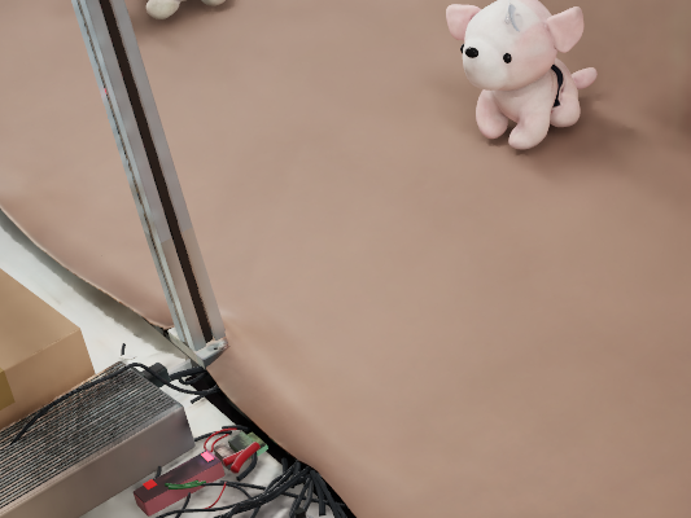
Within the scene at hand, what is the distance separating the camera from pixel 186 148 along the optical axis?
10.506 ft

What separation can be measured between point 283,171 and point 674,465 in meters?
0.771

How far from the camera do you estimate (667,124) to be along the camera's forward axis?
9.862 ft

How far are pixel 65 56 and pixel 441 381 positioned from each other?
3.213 ft

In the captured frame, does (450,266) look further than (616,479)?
Yes

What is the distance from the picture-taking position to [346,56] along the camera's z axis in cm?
330.4

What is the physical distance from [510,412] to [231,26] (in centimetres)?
97.6

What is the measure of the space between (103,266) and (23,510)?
1.513 feet

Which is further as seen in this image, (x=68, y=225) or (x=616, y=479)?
(x=68, y=225)

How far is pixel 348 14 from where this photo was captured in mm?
3394

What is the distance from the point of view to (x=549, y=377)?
266.0 centimetres

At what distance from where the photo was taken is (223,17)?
11.366ft

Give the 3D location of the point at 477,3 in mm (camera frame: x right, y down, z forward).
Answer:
(164, -318, 3344)

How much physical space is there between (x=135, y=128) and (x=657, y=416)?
1.928ft

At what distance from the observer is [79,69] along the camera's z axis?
343.3 centimetres

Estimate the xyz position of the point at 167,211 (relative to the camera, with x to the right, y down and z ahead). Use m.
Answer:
(-0.180, -0.048, 2.734)

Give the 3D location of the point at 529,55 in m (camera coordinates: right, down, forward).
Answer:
(0.202, -0.224, 2.950)

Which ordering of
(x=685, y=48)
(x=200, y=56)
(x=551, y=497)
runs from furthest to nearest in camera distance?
(x=200, y=56)
(x=685, y=48)
(x=551, y=497)

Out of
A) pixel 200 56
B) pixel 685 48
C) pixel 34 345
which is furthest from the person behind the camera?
pixel 200 56

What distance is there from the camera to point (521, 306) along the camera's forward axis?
277.3cm

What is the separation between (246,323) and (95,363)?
17.3 centimetres

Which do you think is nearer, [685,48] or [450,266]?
[450,266]

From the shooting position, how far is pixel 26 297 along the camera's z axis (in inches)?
110.78
